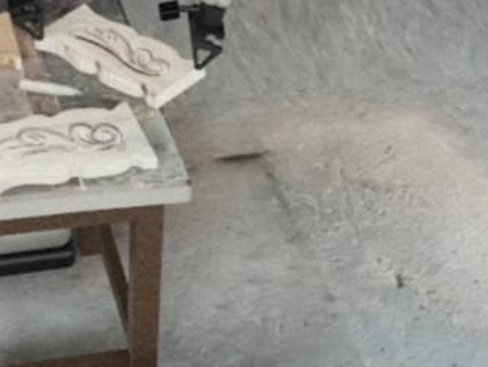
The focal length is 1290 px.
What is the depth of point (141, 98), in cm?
278.3
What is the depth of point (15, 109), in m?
2.71
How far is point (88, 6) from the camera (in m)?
2.95
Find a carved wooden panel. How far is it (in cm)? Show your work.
Pixel: (143, 58)
Edges: (53, 22), (185, 89)
Size in pixels = √((185 - 53)² + (89 - 22)²) = 148 px
Physical size ≈ 34.6 cm
Distance = focal length · physical size / size in pixels = 1290 · 34.6 / 148 = 301.6 cm
